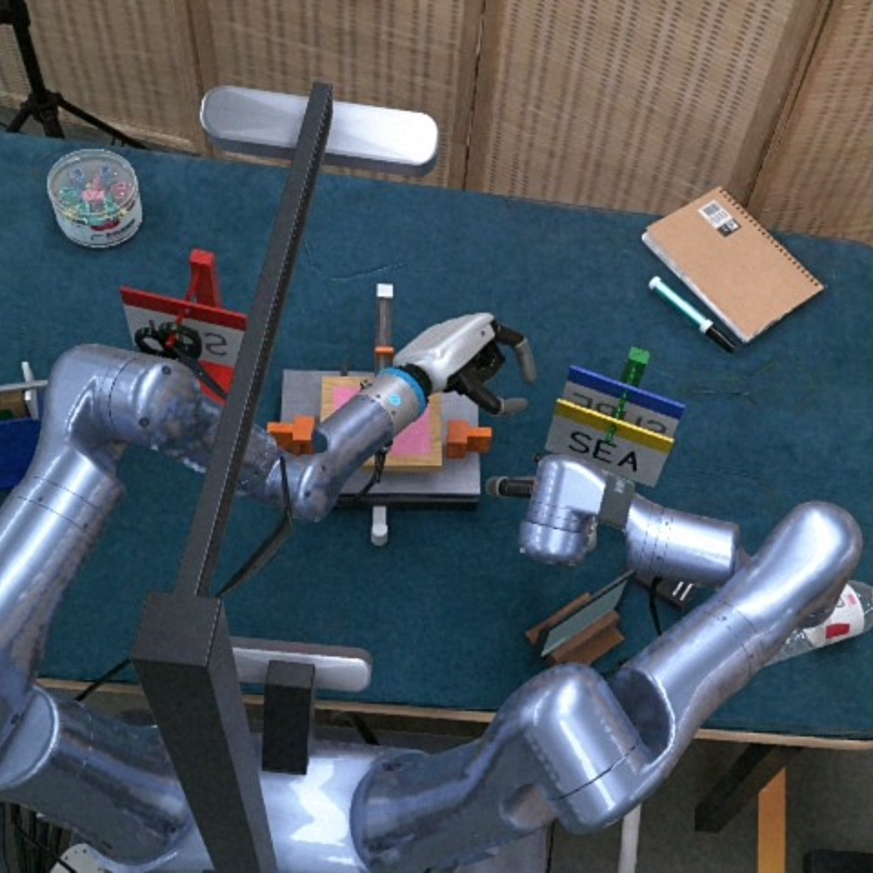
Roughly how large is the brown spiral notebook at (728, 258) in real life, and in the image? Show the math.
Physical size ≈ 20.8 cm
Edge pixels: (679, 209), (784, 314)
Size in the image = √((784 - 679)² + (314 - 209)²) = 148 px
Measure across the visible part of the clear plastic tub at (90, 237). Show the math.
Physical size ≈ 9.3 cm
Edge pixels: (62, 228), (141, 216)
Size in the image = √((141 - 62)² + (228 - 216)²) = 80 px
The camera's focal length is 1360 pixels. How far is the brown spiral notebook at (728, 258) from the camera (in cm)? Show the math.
Distance = focal length · physical size / size in the image = 1360 · 20.8 / 148 = 191.1 cm
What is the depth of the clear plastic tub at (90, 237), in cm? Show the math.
Distance = focal length · physical size / size in the image = 1360 · 9.3 / 80 = 158.1 cm
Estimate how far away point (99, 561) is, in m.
1.485
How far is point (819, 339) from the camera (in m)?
1.812
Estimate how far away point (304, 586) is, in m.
1.514
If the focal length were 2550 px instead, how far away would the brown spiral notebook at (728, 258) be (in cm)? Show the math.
Distance = focal length · physical size / size in the image = 2550 · 20.8 / 148 = 358.4 cm
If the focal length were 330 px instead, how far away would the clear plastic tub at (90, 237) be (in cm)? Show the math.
Distance = focal length · physical size / size in the image = 330 · 9.3 / 80 = 38.4 cm
